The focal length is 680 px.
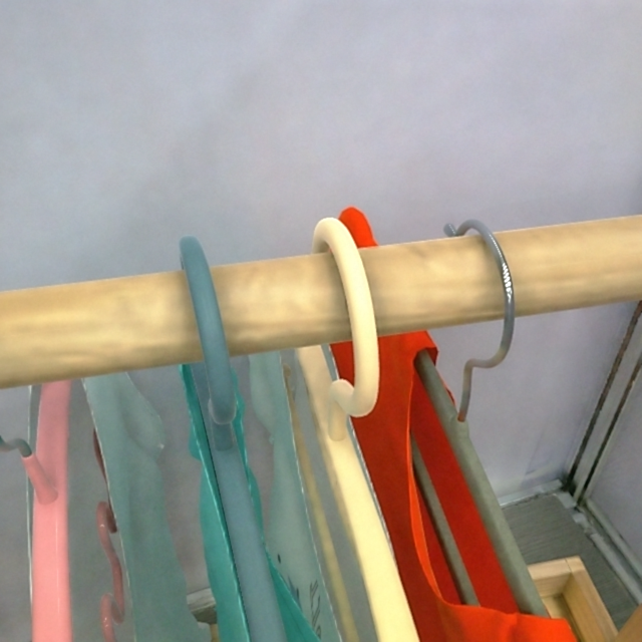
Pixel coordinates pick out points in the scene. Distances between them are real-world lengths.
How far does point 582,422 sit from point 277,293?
68.6 cm

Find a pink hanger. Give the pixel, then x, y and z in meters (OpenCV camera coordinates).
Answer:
[55,580], at (-0.082, 0.080, 0.210)

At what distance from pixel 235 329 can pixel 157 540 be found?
0.982 feet

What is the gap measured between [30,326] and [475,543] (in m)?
0.23

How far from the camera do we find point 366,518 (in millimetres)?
234

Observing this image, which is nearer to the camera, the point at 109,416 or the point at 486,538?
the point at 486,538

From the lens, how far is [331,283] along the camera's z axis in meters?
0.20

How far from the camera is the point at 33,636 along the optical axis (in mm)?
201

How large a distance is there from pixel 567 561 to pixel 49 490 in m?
0.60

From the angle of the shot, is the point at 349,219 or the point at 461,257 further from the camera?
the point at 349,219

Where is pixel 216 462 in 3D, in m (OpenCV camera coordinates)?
(-0.037, 0.049, 0.237)

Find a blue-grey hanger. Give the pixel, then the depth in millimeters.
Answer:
[260, 589], 211 millimeters

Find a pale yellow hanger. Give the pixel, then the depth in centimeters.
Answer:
(364, 519), 23.3 centimeters

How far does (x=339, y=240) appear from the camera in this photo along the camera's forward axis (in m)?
0.20

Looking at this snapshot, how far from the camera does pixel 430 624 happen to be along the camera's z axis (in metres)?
0.28

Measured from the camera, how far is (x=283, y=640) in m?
0.20

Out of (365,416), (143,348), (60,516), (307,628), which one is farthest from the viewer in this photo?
(365,416)

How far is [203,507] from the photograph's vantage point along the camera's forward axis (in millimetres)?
378

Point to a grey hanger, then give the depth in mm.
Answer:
(480, 490), 237 mm

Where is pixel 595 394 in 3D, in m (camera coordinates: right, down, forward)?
(0.304, 0.082, 0.754)

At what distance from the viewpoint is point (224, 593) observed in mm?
345
